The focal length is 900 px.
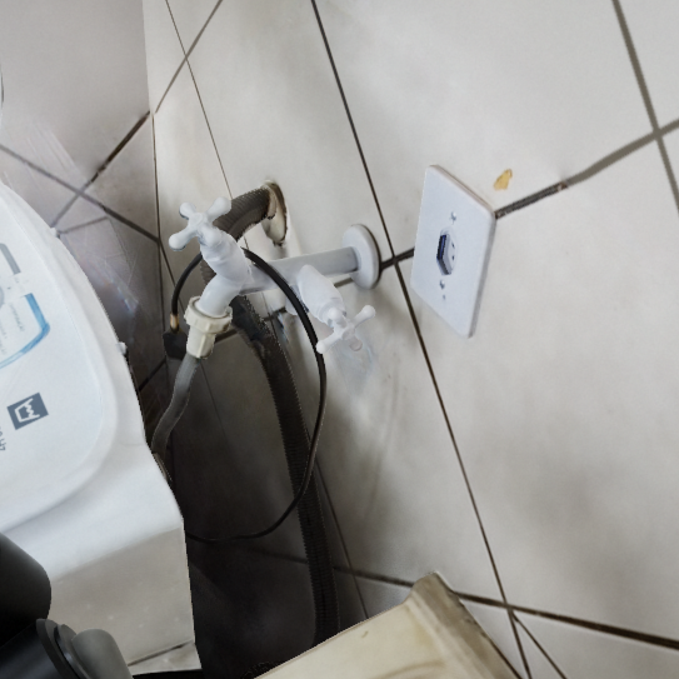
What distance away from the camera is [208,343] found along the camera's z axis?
754mm

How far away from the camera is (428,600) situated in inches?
32.47

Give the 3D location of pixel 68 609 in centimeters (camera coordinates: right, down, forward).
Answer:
(-20.4, 20.3, 68.8)

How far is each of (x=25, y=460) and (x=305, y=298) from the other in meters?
0.252

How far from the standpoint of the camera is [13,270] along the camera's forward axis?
85.8cm

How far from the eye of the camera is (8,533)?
25.95 inches

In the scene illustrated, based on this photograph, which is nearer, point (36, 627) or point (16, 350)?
point (36, 627)

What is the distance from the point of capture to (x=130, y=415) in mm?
742

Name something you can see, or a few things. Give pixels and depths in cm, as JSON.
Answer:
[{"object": "double valve", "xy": [305, 271], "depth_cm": 74.8}, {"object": "wall socket", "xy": [457, 220], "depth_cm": 64.7}, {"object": "black power cord", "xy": [313, 339], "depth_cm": 75.0}]

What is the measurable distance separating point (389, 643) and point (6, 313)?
455 millimetres

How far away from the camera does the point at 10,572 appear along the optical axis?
42.4 cm

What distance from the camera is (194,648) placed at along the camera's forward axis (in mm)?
789

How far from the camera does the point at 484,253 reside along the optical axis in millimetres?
632

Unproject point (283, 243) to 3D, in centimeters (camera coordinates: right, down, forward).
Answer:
(-5.8, -10.0, 92.9)

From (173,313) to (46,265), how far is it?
0.132 metres

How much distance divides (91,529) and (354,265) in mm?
303

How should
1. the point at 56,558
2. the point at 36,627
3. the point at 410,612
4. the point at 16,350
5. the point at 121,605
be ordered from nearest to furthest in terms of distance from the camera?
the point at 36,627, the point at 56,558, the point at 121,605, the point at 16,350, the point at 410,612

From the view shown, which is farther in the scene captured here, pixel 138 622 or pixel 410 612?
pixel 410 612
